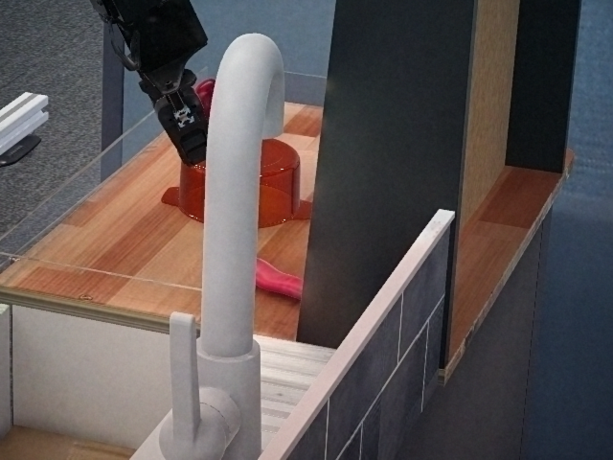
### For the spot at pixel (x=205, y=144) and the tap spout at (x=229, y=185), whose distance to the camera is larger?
the spot at pixel (x=205, y=144)

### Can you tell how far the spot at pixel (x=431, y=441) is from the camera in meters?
approximately 1.27 meters

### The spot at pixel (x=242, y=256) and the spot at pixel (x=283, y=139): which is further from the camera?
the spot at pixel (x=283, y=139)

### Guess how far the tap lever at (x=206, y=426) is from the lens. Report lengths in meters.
approximately 1.03 meters

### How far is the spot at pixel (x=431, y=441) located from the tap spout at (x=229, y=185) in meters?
approximately 0.31 meters

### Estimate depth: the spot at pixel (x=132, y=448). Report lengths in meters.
approximately 1.31 meters

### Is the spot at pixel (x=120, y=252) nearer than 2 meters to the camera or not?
yes

